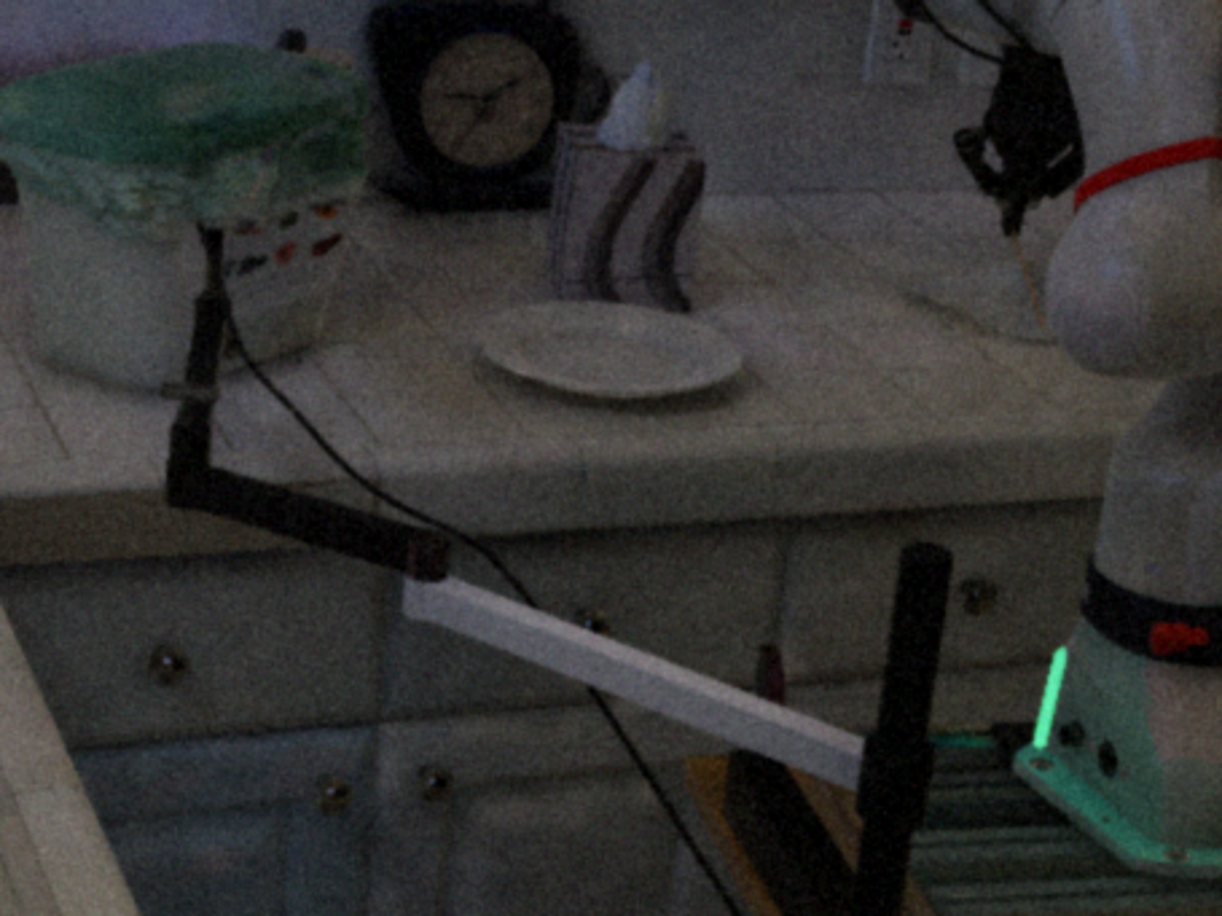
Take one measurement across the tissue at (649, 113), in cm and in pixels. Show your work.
True span ≈ 5.5 cm
Opposite edges: (612, 97), (671, 124)
Apparent span = √((671 − 612)² + (124 − 97)²) = 65 px
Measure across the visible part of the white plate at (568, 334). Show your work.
True span ≈ 20.9 cm
Opposite edges: (480, 349), (737, 349)
Apparent span = 737 − 480 = 257 px
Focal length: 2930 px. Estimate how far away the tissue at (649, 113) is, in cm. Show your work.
Distance from the camera = focal length × true span ÷ apparent span = 2930 × 5.5 ÷ 65 = 247.9 cm
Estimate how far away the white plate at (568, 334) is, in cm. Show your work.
Distance from the camera = focal length × true span ÷ apparent span = 2930 × 20.9 ÷ 257 = 238.3 cm
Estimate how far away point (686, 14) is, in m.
2.713
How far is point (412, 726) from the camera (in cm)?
221.5
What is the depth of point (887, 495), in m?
2.265
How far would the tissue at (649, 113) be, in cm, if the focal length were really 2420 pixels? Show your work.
Distance from the camera = focal length × true span ÷ apparent span = 2420 × 5.5 ÷ 65 = 204.8 cm
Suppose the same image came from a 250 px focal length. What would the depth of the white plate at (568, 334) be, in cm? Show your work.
Distance from the camera = focal length × true span ÷ apparent span = 250 × 20.9 ÷ 257 = 20.3 cm
